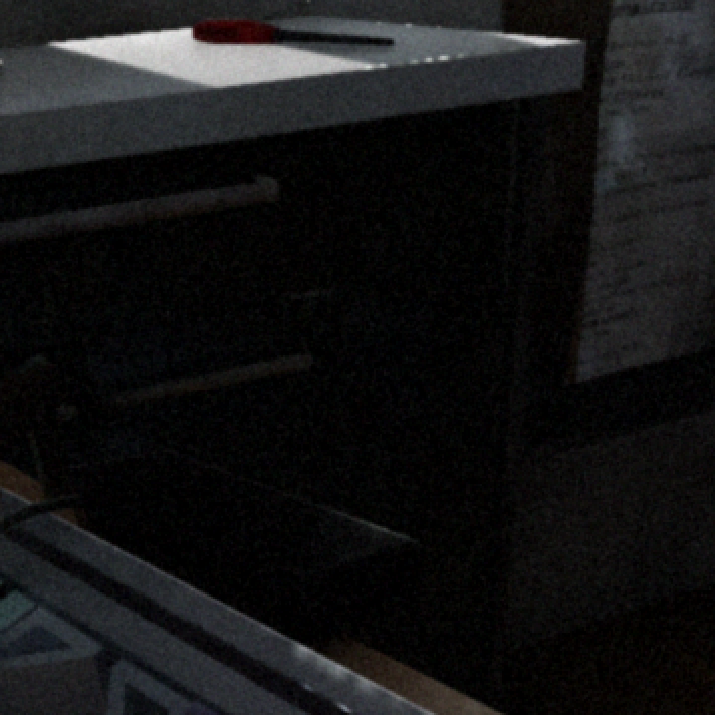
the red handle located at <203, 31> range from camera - 35in
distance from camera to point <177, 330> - 26in
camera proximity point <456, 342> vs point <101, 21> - point <456, 342>
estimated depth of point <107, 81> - 26in
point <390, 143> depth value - 27in
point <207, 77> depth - 25in
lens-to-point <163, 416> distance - 27in
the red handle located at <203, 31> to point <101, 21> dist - 12in
